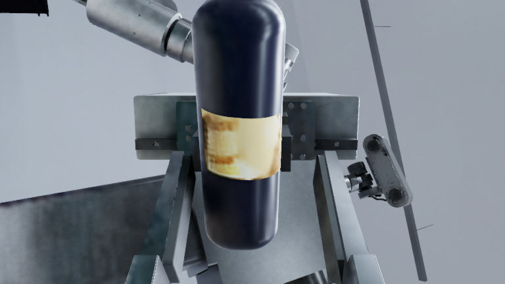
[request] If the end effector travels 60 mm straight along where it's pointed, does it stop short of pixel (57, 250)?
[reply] yes
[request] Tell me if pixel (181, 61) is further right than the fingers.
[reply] no
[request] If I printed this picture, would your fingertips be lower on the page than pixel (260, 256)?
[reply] No.
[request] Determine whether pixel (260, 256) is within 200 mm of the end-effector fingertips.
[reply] no
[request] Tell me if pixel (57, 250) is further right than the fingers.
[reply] no
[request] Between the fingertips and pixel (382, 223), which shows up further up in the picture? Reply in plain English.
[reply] In the picture, the fingertips appear further up.
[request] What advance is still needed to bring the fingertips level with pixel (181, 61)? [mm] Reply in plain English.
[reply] 302 mm forward.
